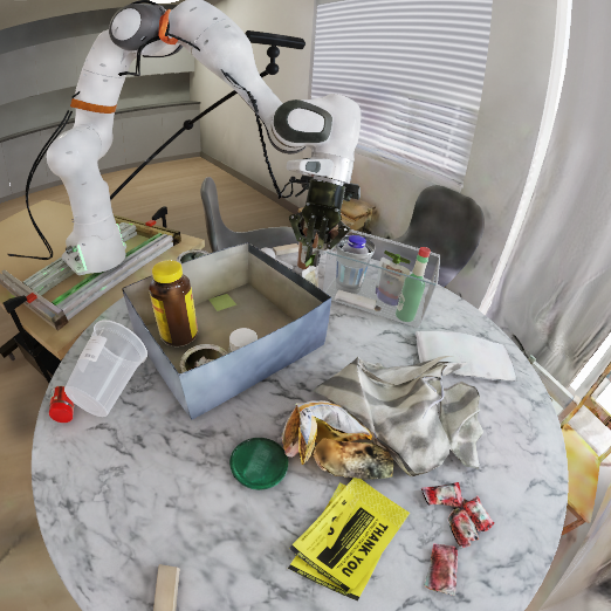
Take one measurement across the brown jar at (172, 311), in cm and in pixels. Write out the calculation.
True size ≈ 7.8 cm
Endpoints: (154, 315), (194, 308)
Apparent size = √((194 - 154)² + (315 - 308)²) = 41 px
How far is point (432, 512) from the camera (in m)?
0.388
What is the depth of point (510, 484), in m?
0.407
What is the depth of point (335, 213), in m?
0.654
